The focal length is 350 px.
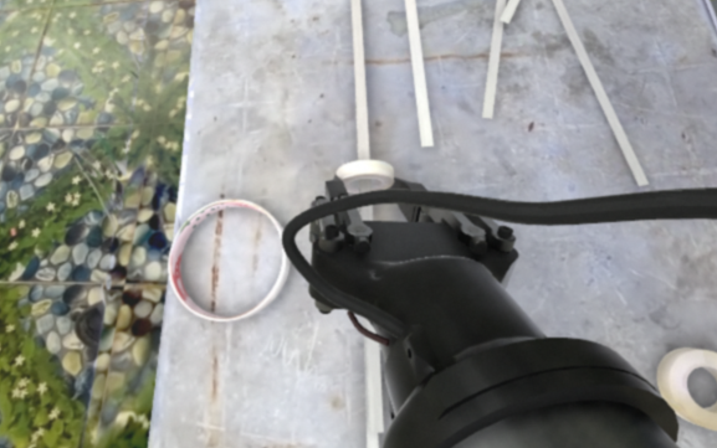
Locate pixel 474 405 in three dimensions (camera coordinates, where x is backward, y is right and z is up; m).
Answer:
(-0.074, 0.023, -0.036)

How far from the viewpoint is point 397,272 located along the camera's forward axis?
0.424ft

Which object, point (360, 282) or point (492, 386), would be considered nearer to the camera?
point (492, 386)

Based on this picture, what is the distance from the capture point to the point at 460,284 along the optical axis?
114 millimetres

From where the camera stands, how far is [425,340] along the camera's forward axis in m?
0.102

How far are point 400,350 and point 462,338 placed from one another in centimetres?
1.9

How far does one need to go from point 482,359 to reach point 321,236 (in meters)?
0.080

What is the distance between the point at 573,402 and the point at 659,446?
14 millimetres

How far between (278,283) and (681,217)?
0.709 feet

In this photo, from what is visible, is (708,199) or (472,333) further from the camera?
(472,333)

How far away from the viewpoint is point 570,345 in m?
0.081

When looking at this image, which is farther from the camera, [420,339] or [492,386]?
[420,339]

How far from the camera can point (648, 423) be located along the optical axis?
2.97 inches

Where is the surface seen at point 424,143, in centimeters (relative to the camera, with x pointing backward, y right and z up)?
(-27.5, 5.0, 6.3)

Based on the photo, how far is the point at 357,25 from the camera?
0.295 metres

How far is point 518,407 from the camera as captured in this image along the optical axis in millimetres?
72

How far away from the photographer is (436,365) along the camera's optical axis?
9.5 cm
